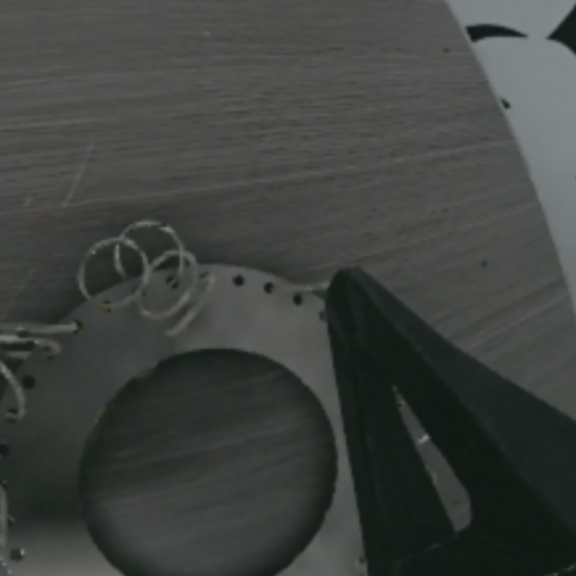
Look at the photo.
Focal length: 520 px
The estimated depth of the spot at pixel (247,550) from the camera is 167 mm.
The spot at pixel (537,355) is at a depth of 245 mm.
The distance from the camera to the spot at pixel (450,426) is 75 mm.
In this image, the depth of the spot at pixel (281,342) is roughly 177 mm.
The distance of the spot at pixel (450,426) from the spot at pixel (281,542) is about 122 mm.
The spot at pixel (25,80) has a depth from the camera of 163 mm.
The spot at pixel (281,542) has a depth from the camera of 173 mm.
The distance from the spot at pixel (537,355) to the spot at pixel (247,550) is 164 mm.
